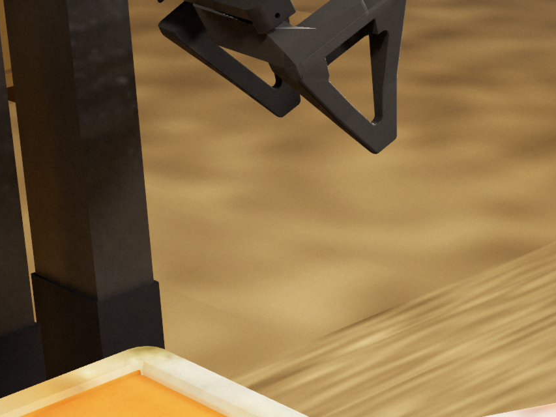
(1) Depth of the spot at pixel x=53, y=370 from the viewer (cm)? A rough figure will do. Write numbers in words.
Solution: one hundred fifteen centimetres
(2) Can you tell if the spot at pixel x=2, y=74 is closer to the camera than the spot at pixel x=234, y=399?
Solution: no
(3) Determine whether the spot at pixel x=90, y=96 is located at a distance greater than 50 centimetres from the camera.
Solution: yes
(4) I'm trying to tell which is farther from the camera, the spot at pixel x=168, y=403 or the spot at pixel x=10, y=295.
Solution: the spot at pixel x=10, y=295
(5) Less than 200 centimetres from the camera: is that where the spot at pixel x=92, y=148 is?
Solution: yes
(6) how far apart the spot at pixel x=2, y=74 and the spot at pixel x=92, y=148
(in cm) A rough figure will do. Write numbers in words.
Solution: eight centimetres
